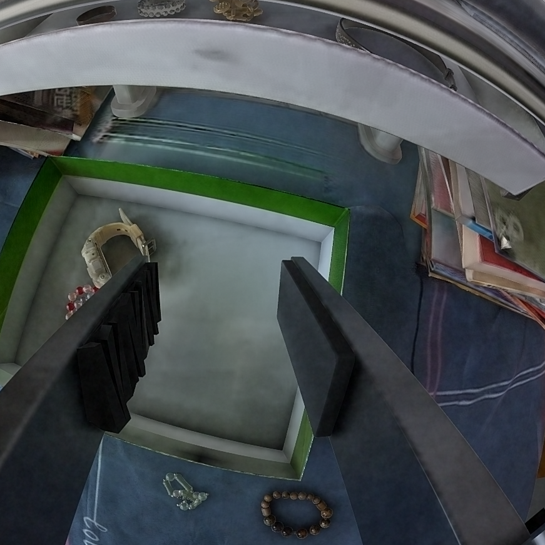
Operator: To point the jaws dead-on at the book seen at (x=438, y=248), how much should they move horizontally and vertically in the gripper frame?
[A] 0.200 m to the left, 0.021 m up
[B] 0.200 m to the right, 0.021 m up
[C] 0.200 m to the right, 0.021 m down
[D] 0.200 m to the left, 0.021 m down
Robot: [C]
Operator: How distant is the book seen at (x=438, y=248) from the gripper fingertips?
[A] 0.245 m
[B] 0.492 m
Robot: [A]
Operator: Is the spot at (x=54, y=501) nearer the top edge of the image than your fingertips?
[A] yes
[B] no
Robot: [B]
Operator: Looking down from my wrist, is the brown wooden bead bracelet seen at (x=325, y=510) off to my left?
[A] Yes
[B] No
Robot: [B]
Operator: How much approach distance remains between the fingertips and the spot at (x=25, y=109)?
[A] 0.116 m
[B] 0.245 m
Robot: [B]
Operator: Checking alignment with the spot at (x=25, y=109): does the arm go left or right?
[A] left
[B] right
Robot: [A]
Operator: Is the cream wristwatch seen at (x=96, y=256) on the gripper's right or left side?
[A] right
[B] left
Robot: [B]
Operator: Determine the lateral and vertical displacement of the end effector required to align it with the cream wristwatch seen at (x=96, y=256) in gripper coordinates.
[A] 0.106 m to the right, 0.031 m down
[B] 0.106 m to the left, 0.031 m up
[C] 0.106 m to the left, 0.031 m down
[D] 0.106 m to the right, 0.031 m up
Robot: [C]
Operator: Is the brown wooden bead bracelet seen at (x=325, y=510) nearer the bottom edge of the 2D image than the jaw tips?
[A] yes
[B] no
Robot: [A]
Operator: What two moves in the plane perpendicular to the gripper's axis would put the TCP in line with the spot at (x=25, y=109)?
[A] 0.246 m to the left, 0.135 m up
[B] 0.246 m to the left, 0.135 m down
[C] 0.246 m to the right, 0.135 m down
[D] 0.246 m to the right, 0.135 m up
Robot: [A]
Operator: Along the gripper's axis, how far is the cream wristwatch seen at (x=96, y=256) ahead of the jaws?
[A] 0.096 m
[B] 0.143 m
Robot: [B]
